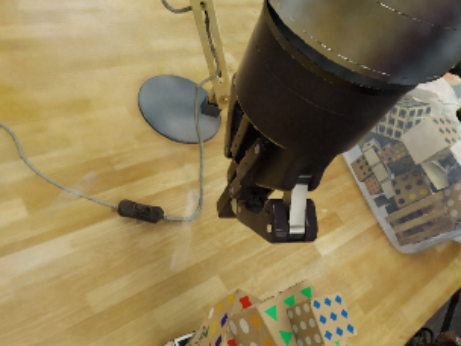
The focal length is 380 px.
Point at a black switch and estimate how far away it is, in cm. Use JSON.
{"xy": [123, 207], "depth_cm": 50.1}
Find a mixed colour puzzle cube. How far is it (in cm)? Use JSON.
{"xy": [214, 343], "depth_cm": 31.9}
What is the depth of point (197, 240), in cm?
53.9
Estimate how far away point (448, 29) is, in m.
0.12
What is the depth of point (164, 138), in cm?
60.8
